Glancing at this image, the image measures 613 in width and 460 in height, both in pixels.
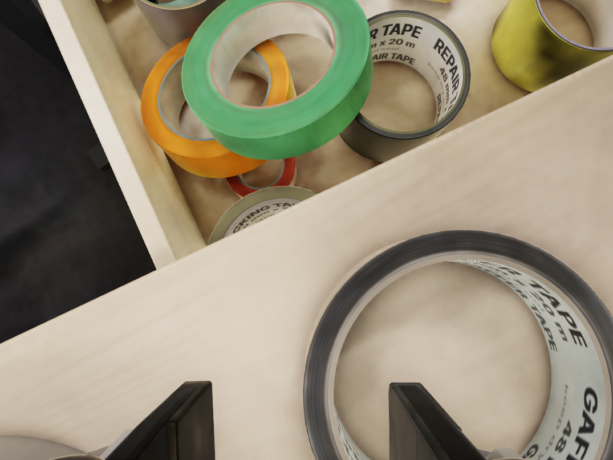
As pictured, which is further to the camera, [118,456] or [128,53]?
[128,53]

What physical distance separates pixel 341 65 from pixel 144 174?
12.8 centimetres

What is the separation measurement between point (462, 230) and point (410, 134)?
0.15 meters

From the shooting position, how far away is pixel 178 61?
0.28 m

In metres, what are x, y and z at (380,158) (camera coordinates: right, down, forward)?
(0.055, -0.053, 0.294)

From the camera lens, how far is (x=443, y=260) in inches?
4.37

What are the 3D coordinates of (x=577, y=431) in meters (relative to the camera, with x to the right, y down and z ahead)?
(0.080, 0.060, 0.115)

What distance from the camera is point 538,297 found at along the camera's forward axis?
123mm

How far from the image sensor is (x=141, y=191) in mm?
217

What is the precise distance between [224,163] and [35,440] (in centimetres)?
17.5

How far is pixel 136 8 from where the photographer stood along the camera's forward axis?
1.050ft

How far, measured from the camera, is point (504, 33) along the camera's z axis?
0.953 feet

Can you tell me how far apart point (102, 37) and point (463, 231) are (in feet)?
0.96

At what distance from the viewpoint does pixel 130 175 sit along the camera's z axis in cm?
21.8

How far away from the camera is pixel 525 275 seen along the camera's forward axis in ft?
0.37

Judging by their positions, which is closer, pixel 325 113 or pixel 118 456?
pixel 118 456
